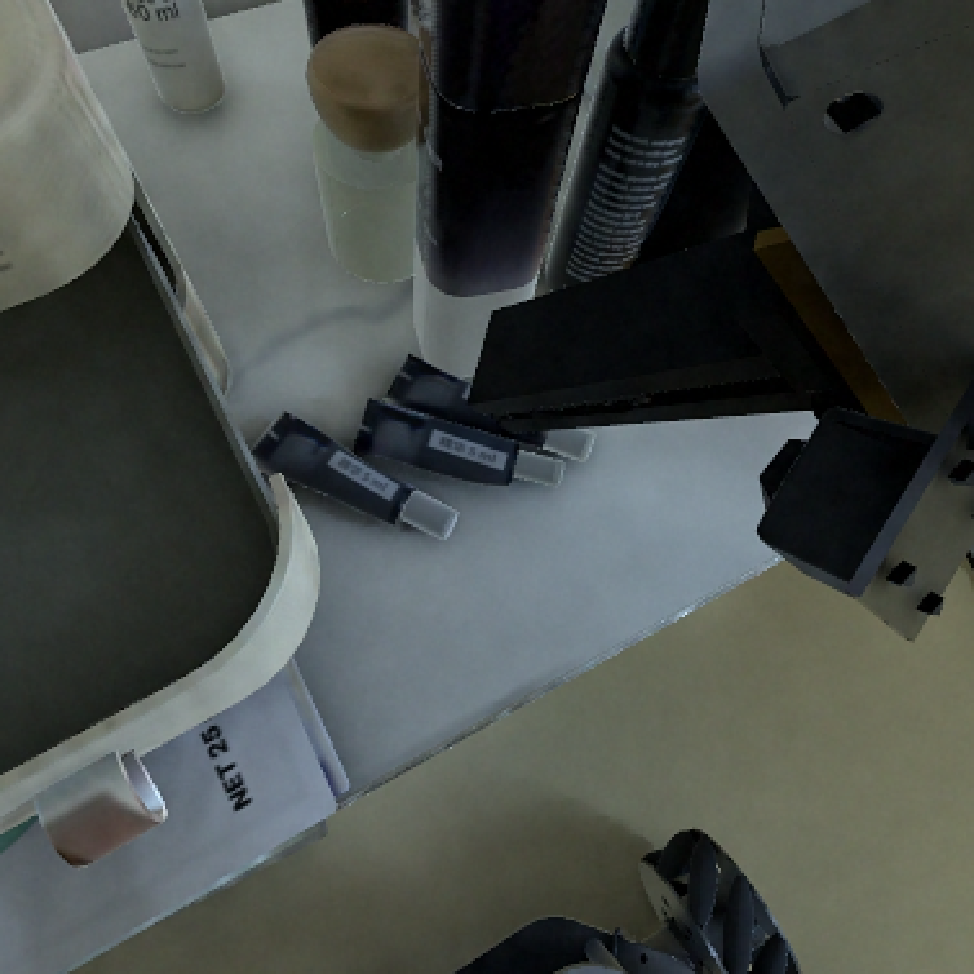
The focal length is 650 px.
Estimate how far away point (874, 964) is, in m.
0.823
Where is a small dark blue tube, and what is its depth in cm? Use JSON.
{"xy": [337, 481], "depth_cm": 25.0}
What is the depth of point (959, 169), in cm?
6.1
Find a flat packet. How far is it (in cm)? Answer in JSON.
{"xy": [298, 683], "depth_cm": 20.3}
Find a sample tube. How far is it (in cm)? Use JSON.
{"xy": [381, 419], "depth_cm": 26.4}
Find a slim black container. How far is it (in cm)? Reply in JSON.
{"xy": [626, 102], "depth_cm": 20.6}
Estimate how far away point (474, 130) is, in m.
0.167
